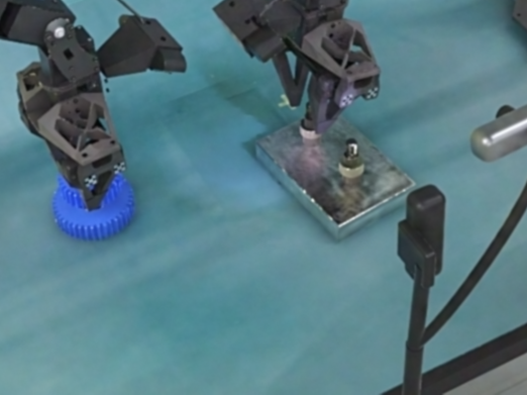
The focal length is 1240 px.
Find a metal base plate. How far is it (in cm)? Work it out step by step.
Location: (326, 187)
Endpoints: (300, 203), (366, 137)
Size in pixels = sqrt((366 - 300)^2 + (203 - 137)^2) = 93 px
True size ≈ 10.5 cm
Depth = focal length * true size / size in pixels = 1240 * 10.5 / 93 = 140.0 cm
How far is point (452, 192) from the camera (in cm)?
130.4
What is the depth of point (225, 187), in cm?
132.2
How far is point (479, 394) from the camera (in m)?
1.976
